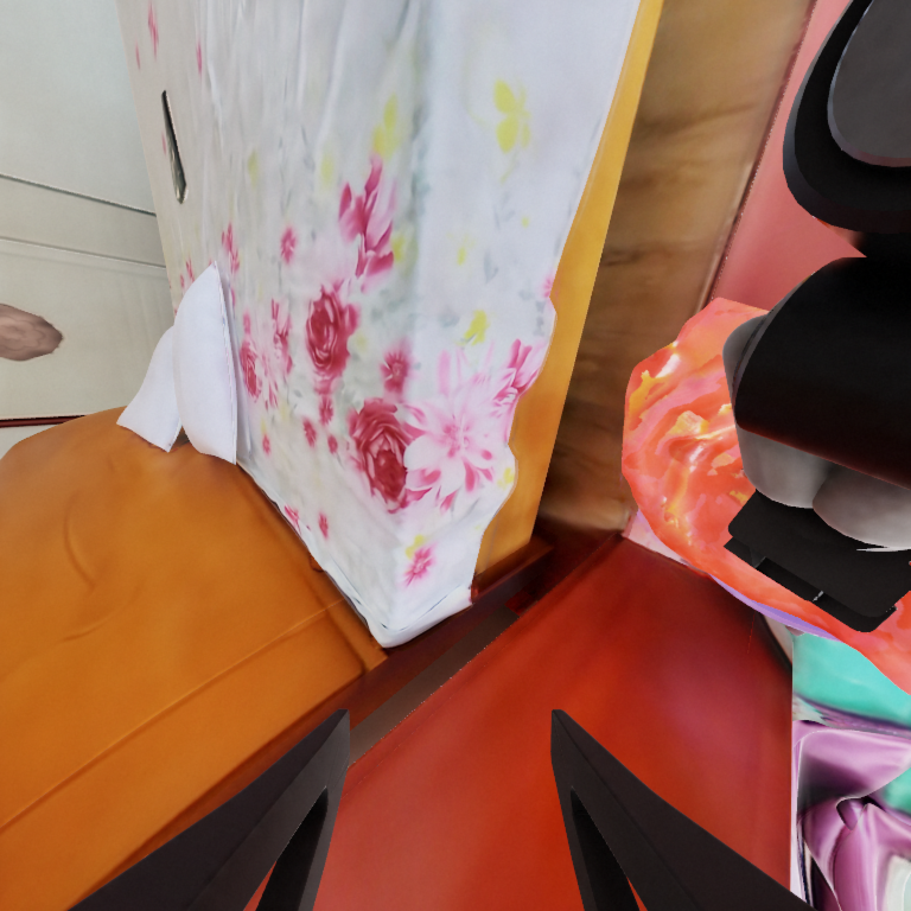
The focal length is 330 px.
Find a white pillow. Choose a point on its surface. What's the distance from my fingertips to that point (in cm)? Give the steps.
Where the fingertips would meet: pixel (450, 731), depth ≈ 8.6 cm
White pillow: pixel (206, 427), depth ≈ 79.8 cm
Forward = object depth - fingertip depth = 79.8 - 8.6 = 71.2 cm
Right of the fingertips ≈ -60.4 cm
Down from the fingertips ≈ -14.1 cm
Total distance = √(forward² + right² + down²) = √(71.2² + (-60.4)² + (-14.1)²) = 94.4 cm
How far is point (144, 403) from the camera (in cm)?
113.3
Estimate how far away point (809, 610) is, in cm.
30.7
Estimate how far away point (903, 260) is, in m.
0.08
